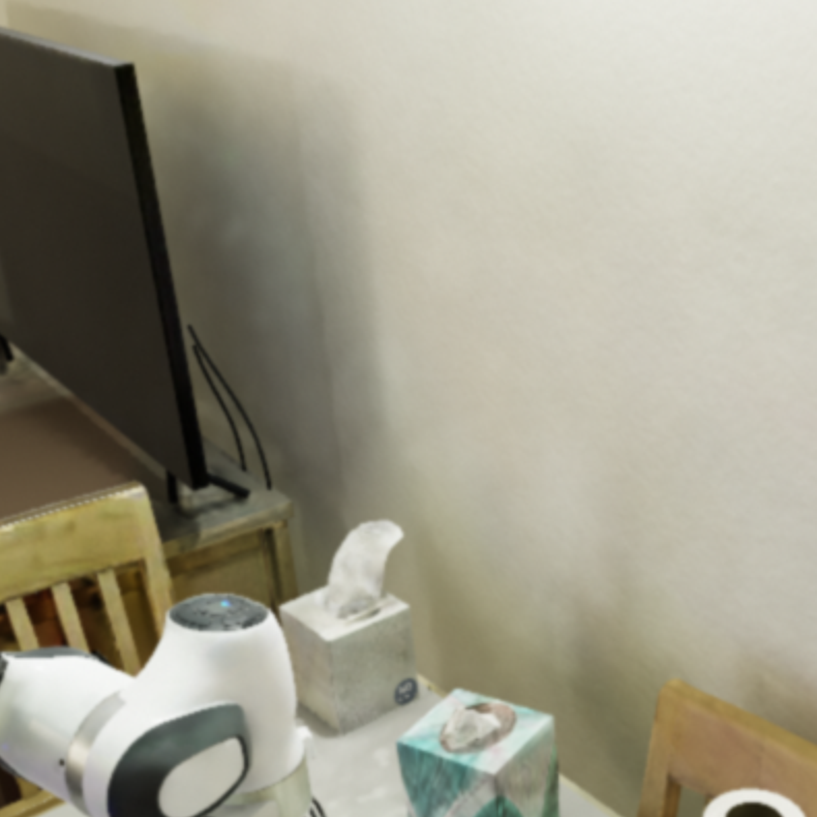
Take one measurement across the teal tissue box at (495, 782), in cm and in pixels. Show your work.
True span ≈ 15.5 cm
Endpoints: (403, 786), (557, 780)
Apparent span = √((557 - 403)² + (786 - 780)²) = 154 px
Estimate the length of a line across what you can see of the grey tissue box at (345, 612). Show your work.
True span ≈ 20.6 cm
Endpoints: (338, 550), (358, 727)
Apparent span = √((358 - 338)² + (727 - 550)²) = 178 px
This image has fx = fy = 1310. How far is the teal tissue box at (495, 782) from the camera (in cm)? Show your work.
Distance = focal length × true span / apparent span = 1310 × 15.5 / 154 = 131.9 cm
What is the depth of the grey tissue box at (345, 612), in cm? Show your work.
Distance = focal length × true span / apparent span = 1310 × 20.6 / 178 = 151.6 cm
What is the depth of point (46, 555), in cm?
177.3
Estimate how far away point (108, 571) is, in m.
1.824
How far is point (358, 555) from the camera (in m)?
1.512
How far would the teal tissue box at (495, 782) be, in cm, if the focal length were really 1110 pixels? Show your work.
Distance = focal length × true span / apparent span = 1110 × 15.5 / 154 = 111.7 cm
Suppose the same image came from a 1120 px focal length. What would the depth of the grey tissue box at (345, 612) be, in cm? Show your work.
Distance = focal length × true span / apparent span = 1120 × 20.6 / 178 = 129.6 cm
